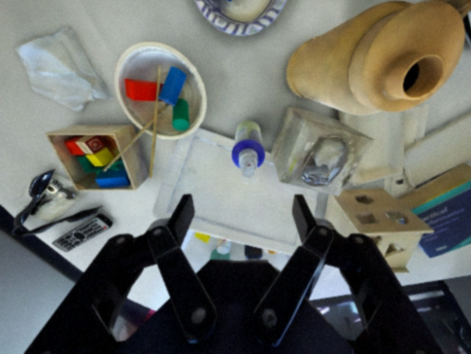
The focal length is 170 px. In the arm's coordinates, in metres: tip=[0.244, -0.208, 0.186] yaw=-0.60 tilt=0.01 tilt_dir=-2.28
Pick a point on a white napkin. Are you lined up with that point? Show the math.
White napkin: pixel (57, 66)
Where the gripper would land: (245, 155)
Gap right in the image ≈ -0.345 m
Gap up in the image ≈ 0.113 m
Image right, in the arm's axes = (cos(yaw), sin(yaw)) = (cos(-0.60), sin(-0.60)) = (0.825, -0.565)
Image up, in the arm's axes = (-sin(yaw), cos(yaw)) = (0.565, 0.825)
Move = gap right · image right + gap up · image up = -0.345 · (0.825, -0.565) + 0.113 · (0.565, 0.825) = (-0.221, 0.288) m
Target = tip + move = (0.244, -0.208) + (-0.221, 0.288) = (0.023, 0.080) m
Distance to move = √((-0.221)² + 0.288²) = 0.363 m
Lined up (within 0.02 m)? 0.363 ≥ 0.02, so no
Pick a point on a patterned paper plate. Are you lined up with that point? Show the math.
Patterned paper plate: pixel (254, 5)
Where the gripper would land: (245, 155)
Gap right in the image ≈ 0.016 m
Gap up in the image ≈ 0.199 m
Image right, in the arm's axes = (cos(yaw), sin(yaw)) = (cos(-0.60), sin(-0.60)) = (0.825, -0.565)
Image up, in the arm's axes = (-sin(yaw), cos(yaw)) = (0.565, 0.825)
Move = gap right · image right + gap up · image up = 0.016 · (0.825, -0.565) + 0.199 · (0.565, 0.825) = (0.126, 0.155) m
Target = tip + move = (0.244, -0.208) + (0.126, 0.155) = (0.370, -0.053) m
Distance to move = √(0.126² + 0.155²) = 0.200 m
Lined up (within 0.02 m)? 0.200 ≥ 0.02, so no
